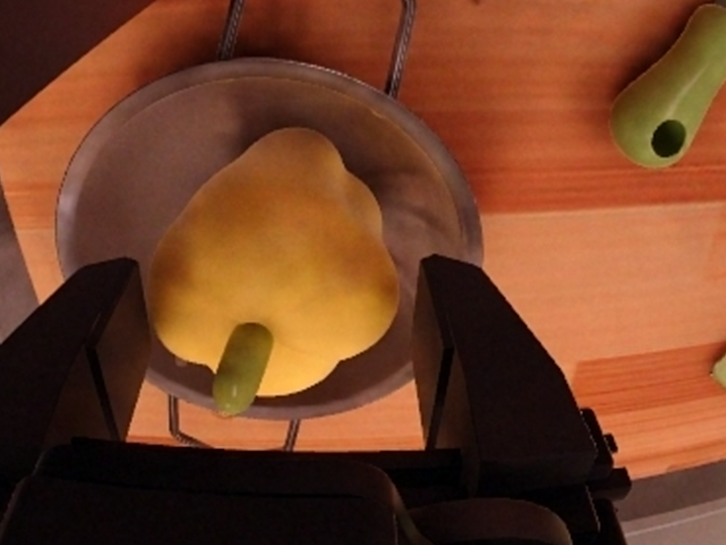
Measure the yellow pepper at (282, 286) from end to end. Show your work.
Real size ≈ 4.2 cm
Edges: (202, 186), (340, 359)
Size in pixels = sqrt((340 - 202)^2 + (359 - 186)^2) = 221 px
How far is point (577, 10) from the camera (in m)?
0.139
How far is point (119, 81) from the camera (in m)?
0.149
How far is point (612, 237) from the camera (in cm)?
16.9
